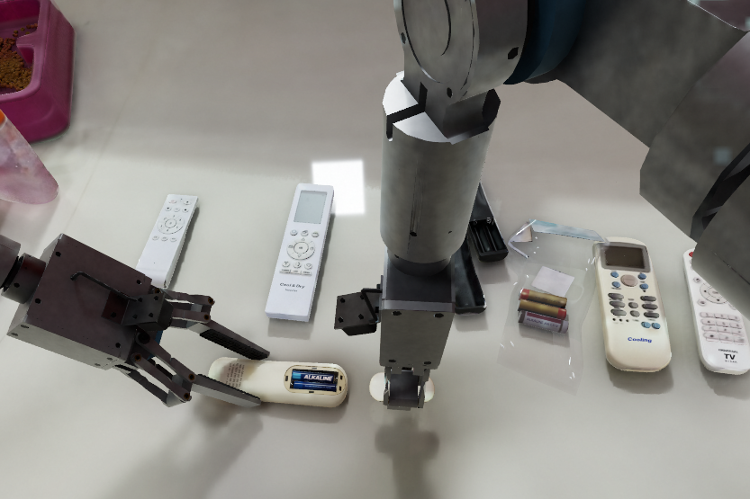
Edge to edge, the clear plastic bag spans 80 mm.
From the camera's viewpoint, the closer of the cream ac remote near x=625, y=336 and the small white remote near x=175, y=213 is the cream ac remote.
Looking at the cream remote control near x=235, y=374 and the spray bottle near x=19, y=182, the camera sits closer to the cream remote control.
